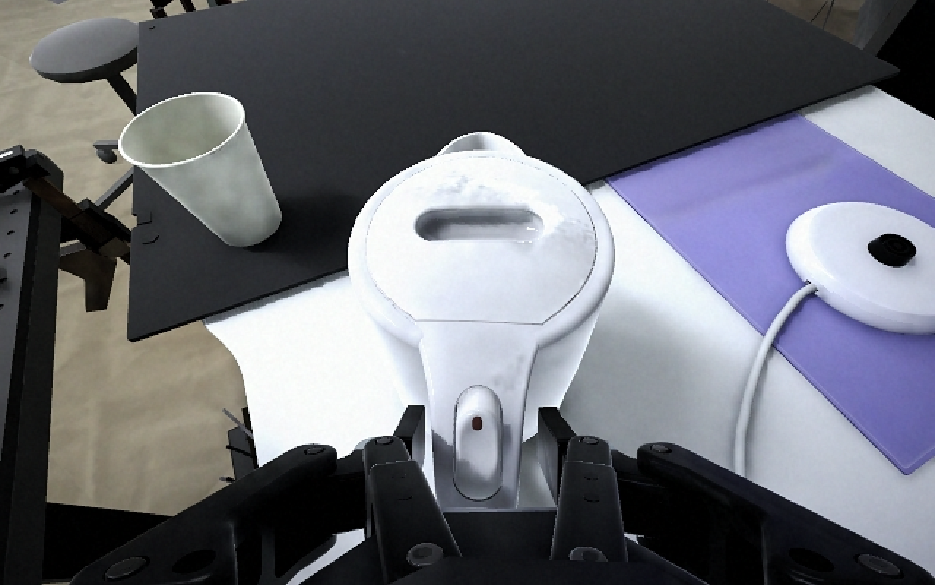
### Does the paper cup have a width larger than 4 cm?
yes

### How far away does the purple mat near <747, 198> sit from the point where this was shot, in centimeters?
About 40.4 cm.

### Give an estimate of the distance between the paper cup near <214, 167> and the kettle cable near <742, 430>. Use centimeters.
roughly 41.9 cm

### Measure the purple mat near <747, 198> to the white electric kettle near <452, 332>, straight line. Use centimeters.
Just about 39.1 cm.

